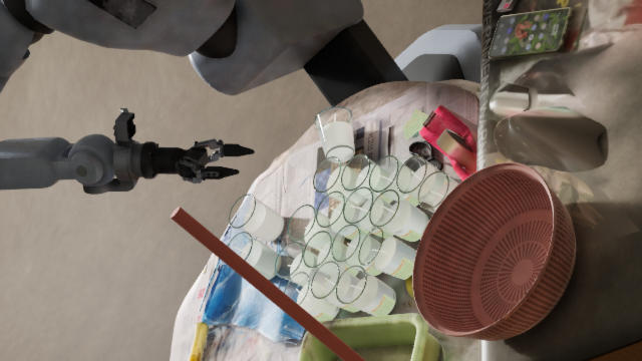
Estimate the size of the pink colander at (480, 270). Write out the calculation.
Physical size ≈ 27.2 cm
Edge pixels: (428, 323), (556, 195)
Size in pixels = √((556 - 428)² + (323 - 195)²) = 181 px
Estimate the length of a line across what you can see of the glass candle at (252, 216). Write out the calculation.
Physical size ≈ 10.3 cm
Edge pixels: (232, 206), (282, 231)
Size in pixels = √((282 - 232)² + (231 - 206)²) = 56 px
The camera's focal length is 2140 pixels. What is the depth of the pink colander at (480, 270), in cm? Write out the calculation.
Distance = focal length · physical size / size in pixels = 2140 · 27.2 / 181 = 321.6 cm
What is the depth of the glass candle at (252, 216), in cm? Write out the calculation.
Distance = focal length · physical size / size in pixels = 2140 · 10.3 / 56 = 393.6 cm
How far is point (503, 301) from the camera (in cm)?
314.6
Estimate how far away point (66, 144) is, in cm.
399.4
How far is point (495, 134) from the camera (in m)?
3.314
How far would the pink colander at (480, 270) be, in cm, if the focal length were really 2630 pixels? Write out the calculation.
Distance = focal length · physical size / size in pixels = 2630 · 27.2 / 181 = 395.2 cm
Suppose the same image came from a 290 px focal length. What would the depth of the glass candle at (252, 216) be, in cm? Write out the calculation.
Distance = focal length · physical size / size in pixels = 290 · 10.3 / 56 = 53.3 cm
